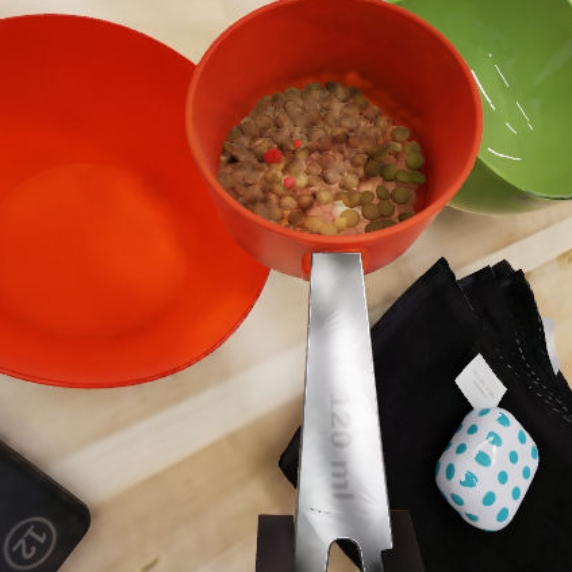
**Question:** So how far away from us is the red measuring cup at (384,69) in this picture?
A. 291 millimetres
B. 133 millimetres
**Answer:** B

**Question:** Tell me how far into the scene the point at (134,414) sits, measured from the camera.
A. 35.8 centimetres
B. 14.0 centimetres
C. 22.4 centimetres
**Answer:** C

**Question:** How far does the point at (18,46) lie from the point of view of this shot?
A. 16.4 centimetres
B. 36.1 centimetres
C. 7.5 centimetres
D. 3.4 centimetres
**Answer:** A

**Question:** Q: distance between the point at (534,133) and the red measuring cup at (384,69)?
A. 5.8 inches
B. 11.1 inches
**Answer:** B

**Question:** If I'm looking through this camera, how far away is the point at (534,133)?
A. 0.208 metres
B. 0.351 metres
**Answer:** B

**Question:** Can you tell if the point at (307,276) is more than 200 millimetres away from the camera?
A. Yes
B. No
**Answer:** B

